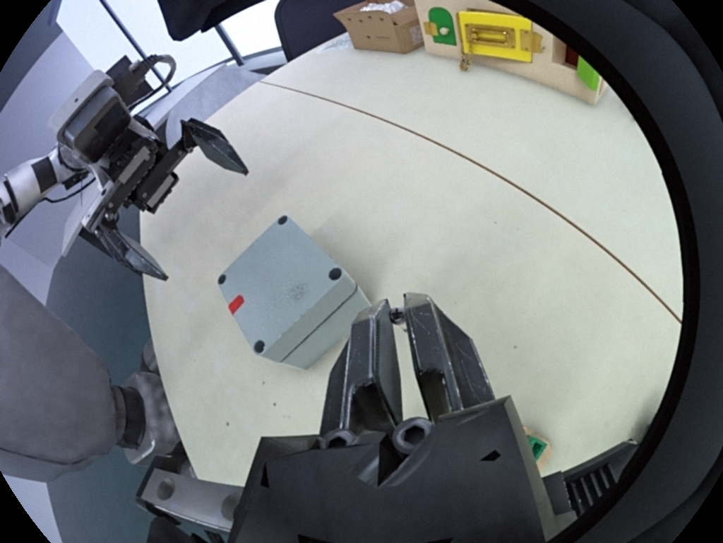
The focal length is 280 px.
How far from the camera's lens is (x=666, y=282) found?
0.454ft

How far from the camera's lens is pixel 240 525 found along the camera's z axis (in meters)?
0.021

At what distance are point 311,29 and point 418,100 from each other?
986 millimetres

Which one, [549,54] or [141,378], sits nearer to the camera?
[549,54]

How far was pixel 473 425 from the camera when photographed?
27mm

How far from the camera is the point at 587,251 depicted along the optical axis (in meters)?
0.177

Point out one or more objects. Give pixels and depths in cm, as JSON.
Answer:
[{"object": "grey lid", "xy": [260, 287], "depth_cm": 17.7}, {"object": "grey box", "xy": [306, 358], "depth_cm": 19.2}]

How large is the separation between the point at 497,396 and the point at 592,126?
323mm

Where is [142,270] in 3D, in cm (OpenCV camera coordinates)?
(-12.9, -0.1, 13.3)

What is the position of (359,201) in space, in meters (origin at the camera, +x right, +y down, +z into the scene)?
(-0.002, -0.068, 0.269)

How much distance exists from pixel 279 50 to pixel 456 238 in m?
1.761

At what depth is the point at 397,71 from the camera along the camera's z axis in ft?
1.269

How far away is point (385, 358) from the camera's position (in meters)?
0.075

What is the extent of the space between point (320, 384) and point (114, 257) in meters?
0.172

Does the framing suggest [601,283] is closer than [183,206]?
Yes

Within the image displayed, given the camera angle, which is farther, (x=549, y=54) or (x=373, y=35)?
(x=373, y=35)

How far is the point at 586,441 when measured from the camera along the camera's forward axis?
0.397ft

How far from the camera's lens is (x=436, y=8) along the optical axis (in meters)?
0.297
